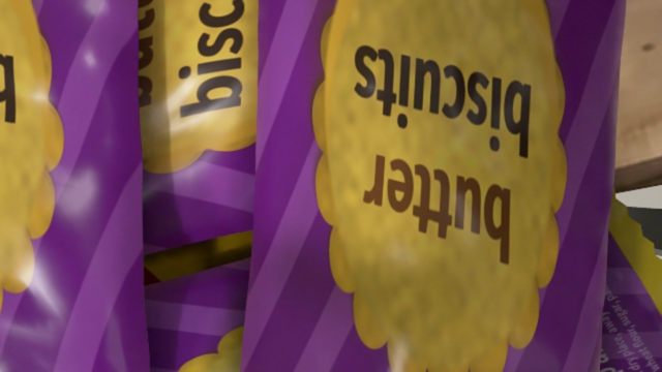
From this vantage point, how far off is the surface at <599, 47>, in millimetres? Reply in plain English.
The estimated depth of the surface at <599, 47> from the camera is 137 millimetres.

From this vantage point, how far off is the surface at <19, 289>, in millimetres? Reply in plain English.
The estimated depth of the surface at <19, 289> from the camera is 133 millimetres.

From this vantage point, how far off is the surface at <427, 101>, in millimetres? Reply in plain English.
The estimated depth of the surface at <427, 101> from the camera is 131 millimetres.

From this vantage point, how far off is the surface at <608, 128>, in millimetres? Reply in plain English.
The estimated depth of the surface at <608, 128> from the camera is 138 millimetres.

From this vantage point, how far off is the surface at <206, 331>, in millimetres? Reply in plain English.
The estimated depth of the surface at <206, 331> from the camera is 152 millimetres.

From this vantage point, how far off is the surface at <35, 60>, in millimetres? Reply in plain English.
The estimated depth of the surface at <35, 60> from the camera is 133 millimetres.

